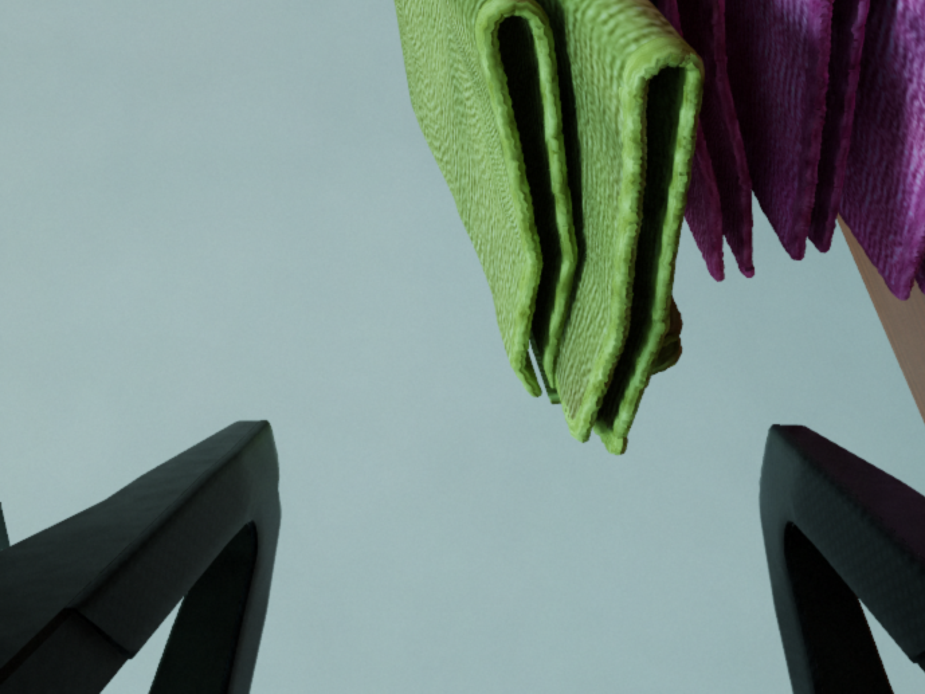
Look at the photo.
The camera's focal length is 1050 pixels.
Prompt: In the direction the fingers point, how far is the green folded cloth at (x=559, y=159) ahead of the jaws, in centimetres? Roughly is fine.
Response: 5 centimetres.

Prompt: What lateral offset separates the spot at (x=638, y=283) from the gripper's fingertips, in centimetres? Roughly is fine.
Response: Right 2 centimetres.

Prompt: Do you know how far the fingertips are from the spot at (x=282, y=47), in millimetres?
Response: 329 millimetres.

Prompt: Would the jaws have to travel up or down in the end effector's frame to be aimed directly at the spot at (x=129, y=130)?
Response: Down.

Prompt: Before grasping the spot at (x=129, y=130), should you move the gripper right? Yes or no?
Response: No.

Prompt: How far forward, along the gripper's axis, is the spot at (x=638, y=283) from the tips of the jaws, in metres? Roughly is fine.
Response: 0.05 metres.

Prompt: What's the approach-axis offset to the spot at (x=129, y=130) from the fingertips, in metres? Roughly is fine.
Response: 0.30 metres.

